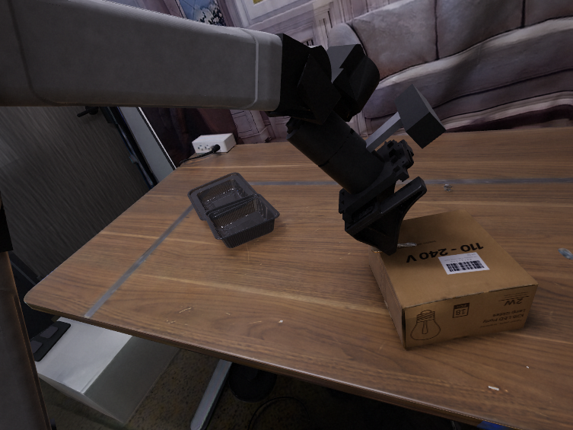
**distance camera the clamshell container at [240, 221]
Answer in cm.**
69.6 cm

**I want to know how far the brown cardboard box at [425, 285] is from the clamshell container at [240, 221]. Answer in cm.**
44.6 cm

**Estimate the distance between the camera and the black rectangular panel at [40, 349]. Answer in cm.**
124.6 cm

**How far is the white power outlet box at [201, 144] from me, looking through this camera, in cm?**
106.6 cm

